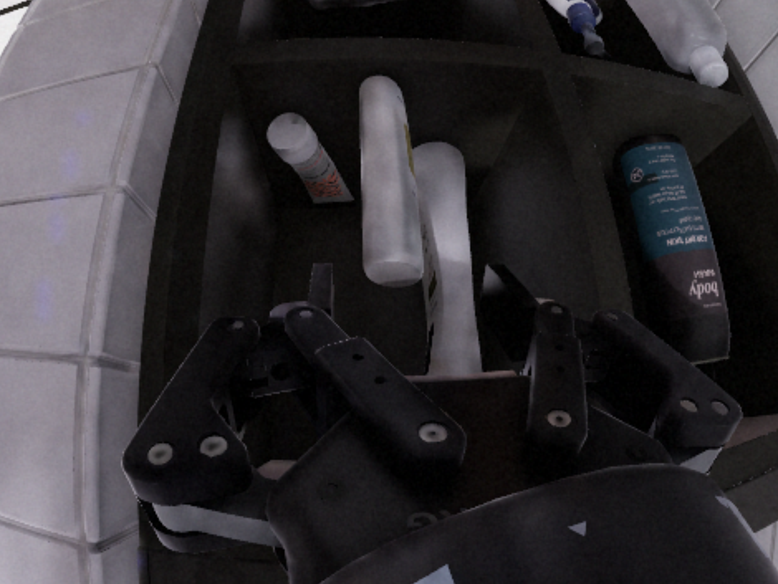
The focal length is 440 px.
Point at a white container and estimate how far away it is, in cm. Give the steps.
Position in the image: (394, 215)
Edge pixels: (360, 182), (415, 181)
Apparent size = sqrt((415 - 360)^2 + (182 - 181)^2) = 55 px
Real size: about 2.9 cm
Distance = focal length * real size / apparent size = 440 * 2.9 / 55 = 23.2 cm
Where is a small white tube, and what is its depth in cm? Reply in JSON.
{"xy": [325, 186], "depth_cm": 33.5}
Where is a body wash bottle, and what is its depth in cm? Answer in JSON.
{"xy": [656, 182], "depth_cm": 26.1}
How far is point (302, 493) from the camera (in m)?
0.07
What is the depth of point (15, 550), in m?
0.12
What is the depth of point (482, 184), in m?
0.37
